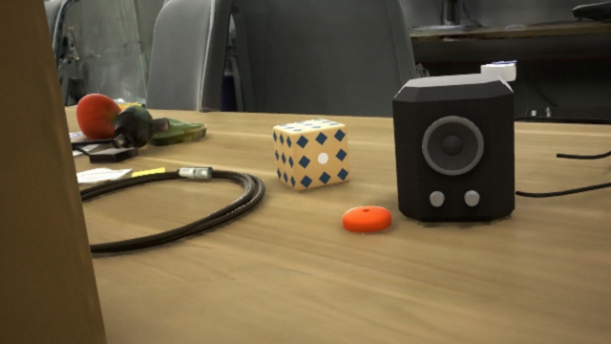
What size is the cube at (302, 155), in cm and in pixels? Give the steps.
Physical size ≈ 7.3 cm
Edge pixels: (276, 158), (348, 151)
Size in pixels = √((348 - 276)² + (158 - 151)²) = 72 px
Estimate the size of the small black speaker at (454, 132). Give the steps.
Physical size ≈ 10.9 cm
Edge pixels: (454, 75), (454, 222)
Size in pixels = 222 - 75 = 147 px
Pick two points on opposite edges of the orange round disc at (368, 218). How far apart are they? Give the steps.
Physical size ≈ 3.6 cm
Edge pixels: (342, 221), (391, 217)
Size in pixels = √((391 - 342)² + (221 - 217)²) = 49 px
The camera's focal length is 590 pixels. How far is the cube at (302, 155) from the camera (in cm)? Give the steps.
Depth = focal length · physical size / size in pixels = 590 · 7.3 / 72 = 59.8 cm
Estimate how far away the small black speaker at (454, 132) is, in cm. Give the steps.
Depth = focal length · physical size / size in pixels = 590 · 10.9 / 147 = 43.7 cm
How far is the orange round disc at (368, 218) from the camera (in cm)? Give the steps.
Depth = focal length · physical size / size in pixels = 590 · 3.6 / 49 = 43.3 cm
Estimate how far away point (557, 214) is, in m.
0.429
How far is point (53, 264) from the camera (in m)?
0.183
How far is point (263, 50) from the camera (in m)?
1.472
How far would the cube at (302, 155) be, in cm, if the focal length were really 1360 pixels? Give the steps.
Depth = focal length · physical size / size in pixels = 1360 · 7.3 / 72 = 137.9 cm
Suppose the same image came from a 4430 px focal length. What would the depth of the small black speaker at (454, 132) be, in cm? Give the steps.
Depth = focal length · physical size / size in pixels = 4430 · 10.9 / 147 = 328.5 cm
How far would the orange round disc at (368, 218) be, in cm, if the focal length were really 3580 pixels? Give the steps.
Depth = focal length · physical size / size in pixels = 3580 · 3.6 / 49 = 263.0 cm
